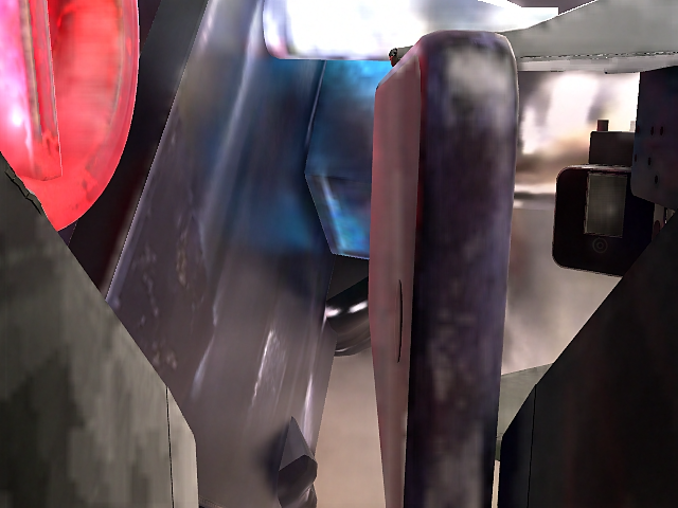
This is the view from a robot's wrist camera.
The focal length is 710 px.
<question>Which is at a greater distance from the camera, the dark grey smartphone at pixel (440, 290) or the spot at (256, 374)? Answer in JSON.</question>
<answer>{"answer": "spot at (256, 374)"}</answer>
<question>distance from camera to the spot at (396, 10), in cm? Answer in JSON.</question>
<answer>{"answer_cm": 51.6}</answer>
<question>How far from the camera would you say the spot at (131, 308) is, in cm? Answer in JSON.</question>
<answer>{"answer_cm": 38.1}</answer>
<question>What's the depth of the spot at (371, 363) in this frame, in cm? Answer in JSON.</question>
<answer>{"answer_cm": 148.7}</answer>
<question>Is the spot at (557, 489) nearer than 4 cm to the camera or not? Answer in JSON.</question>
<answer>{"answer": false}</answer>
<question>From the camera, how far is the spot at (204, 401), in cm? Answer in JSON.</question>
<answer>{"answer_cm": 50.9}</answer>
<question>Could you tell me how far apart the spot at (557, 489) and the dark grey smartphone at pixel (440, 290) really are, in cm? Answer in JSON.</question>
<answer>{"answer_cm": 2.4}</answer>
